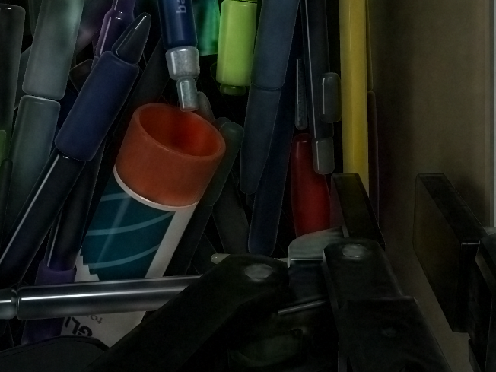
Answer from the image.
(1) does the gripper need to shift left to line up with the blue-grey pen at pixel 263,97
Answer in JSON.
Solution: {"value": true}
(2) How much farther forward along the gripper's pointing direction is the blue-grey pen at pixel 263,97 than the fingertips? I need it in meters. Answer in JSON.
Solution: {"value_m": 0.026}
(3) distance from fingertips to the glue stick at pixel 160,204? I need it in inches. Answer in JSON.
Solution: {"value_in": 2.4}
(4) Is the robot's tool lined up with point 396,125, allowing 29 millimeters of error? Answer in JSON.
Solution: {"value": true}
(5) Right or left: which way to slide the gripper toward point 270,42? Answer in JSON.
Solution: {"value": "left"}
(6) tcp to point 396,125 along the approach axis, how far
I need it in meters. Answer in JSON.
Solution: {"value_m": 0.038}
